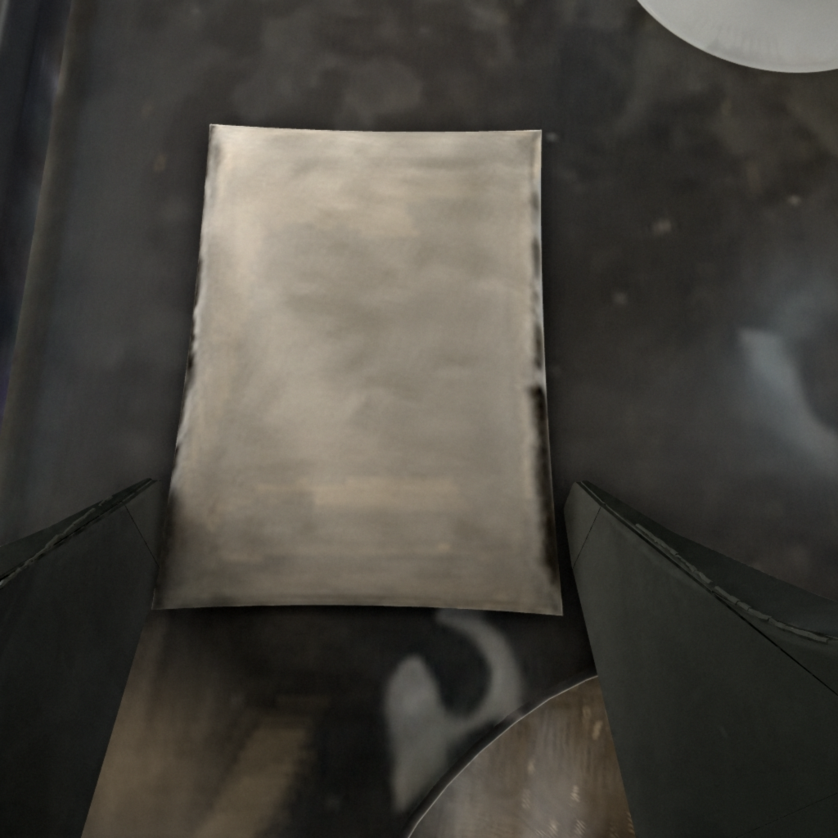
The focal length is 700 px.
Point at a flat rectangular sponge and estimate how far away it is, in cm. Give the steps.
Location: (349, 267)
Edges: (357, 605), (364, 131)
Span in the image = sqrt((364 - 357)^2 + (605 - 131)^2) = 474 px
True span ≈ 11.2 cm
Distance from the camera = focal length * true span / span in the image = 700 * 11.2 / 474 = 16.5 cm
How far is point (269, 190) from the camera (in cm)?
16.6
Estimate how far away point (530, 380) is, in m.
0.15
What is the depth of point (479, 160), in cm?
17.0
